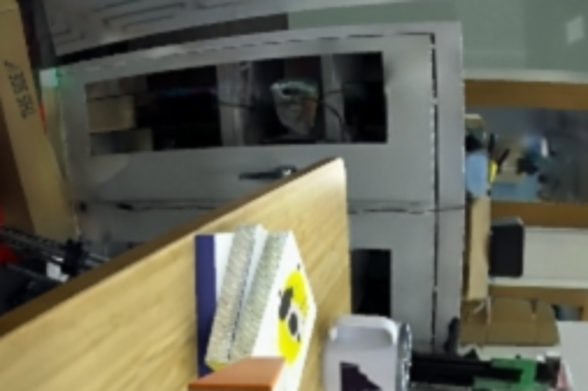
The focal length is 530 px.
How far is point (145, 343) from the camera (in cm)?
25.2
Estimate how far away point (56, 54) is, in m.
1.31
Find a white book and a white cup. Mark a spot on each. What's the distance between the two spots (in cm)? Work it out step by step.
White book: at (212, 257), depth ≈ 29.5 cm
White cup: at (352, 357), depth ≈ 54.9 cm
Difference in the image plane ≈ 15.2 cm
Depth difference = 54.9 - 29.5 = 25.4 cm
Distance = sqrt(difference in the image plane^2 + depth difference^2) = sqrt(15.2^2 + 25.4^2) = 29.6 cm
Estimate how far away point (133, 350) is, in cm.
24.3
